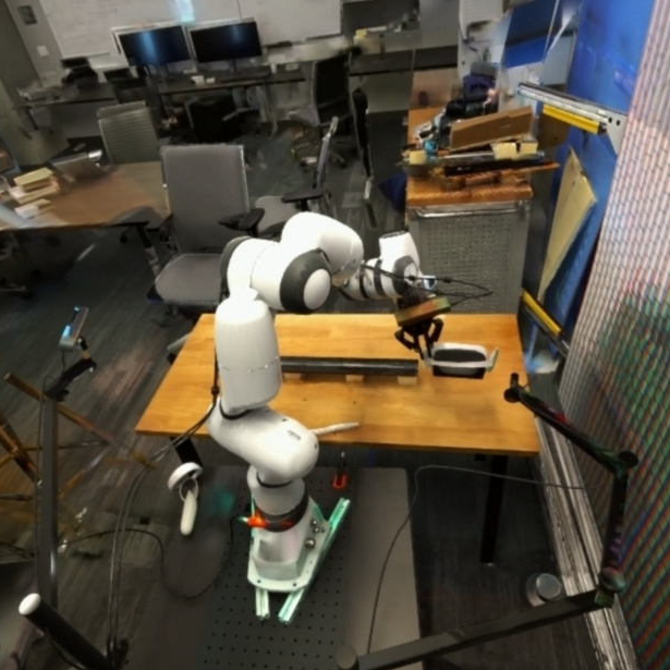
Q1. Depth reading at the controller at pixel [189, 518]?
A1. Its depth is about 128 cm.

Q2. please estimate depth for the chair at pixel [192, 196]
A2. 280 cm.

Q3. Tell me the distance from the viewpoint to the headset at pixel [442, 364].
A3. Estimated at 133 cm.

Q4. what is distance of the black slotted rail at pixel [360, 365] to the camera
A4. Looks like 162 cm.

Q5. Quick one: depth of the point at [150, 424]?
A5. 160 cm from the camera.

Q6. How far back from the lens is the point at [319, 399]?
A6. 159 cm or so.

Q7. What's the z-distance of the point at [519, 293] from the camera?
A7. Roughly 235 cm.

